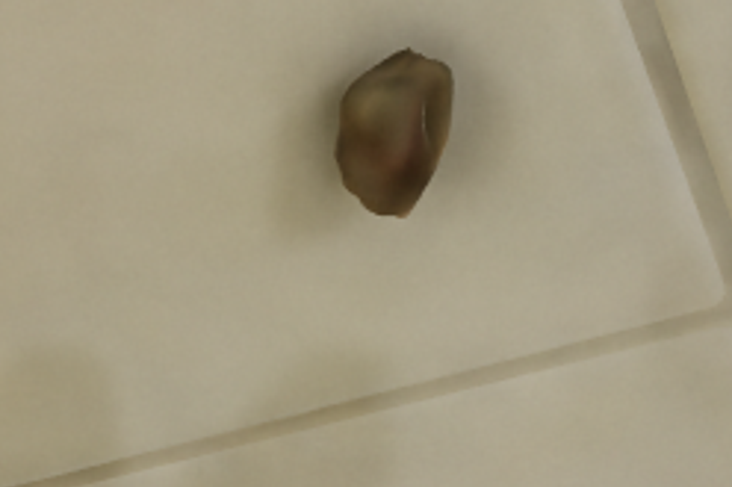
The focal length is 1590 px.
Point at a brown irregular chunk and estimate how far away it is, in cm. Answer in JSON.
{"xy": [391, 172], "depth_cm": 13.3}
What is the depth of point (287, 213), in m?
0.147
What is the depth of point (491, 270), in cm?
15.2
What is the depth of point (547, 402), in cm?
16.4
